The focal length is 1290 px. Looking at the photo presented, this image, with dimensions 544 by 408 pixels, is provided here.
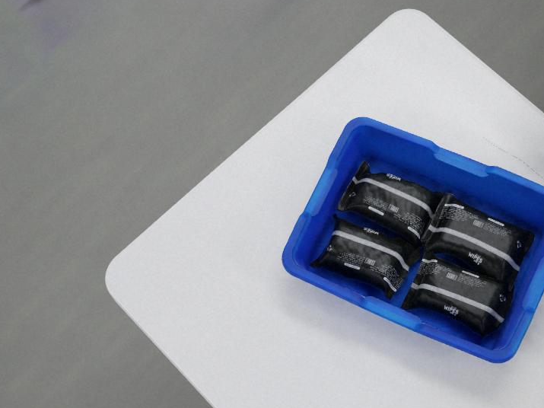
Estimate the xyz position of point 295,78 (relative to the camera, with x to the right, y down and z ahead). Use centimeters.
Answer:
(4.9, -25.9, 265.6)

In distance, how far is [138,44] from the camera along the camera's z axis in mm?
2714

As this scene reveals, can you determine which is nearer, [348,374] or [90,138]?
[348,374]

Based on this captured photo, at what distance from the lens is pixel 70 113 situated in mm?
2672

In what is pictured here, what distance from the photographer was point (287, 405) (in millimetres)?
1666

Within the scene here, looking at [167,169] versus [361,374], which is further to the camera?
[167,169]

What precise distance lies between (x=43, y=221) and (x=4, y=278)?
13.8 cm

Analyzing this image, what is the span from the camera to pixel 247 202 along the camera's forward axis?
5.790ft

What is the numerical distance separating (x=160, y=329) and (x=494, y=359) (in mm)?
442

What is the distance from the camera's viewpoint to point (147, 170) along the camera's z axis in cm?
261.4

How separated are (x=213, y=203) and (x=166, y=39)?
101.5 centimetres

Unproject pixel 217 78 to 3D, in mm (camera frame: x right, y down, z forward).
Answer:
(-114, -262, 2672)

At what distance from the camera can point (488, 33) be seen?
8.703 feet

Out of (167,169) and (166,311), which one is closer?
(166,311)

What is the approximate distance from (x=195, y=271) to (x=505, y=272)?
1.348ft

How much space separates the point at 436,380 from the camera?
1.660 m

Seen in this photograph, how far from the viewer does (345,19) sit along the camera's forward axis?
8.833ft

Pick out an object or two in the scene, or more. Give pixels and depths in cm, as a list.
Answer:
- black packet (445, 233): 168.8 cm
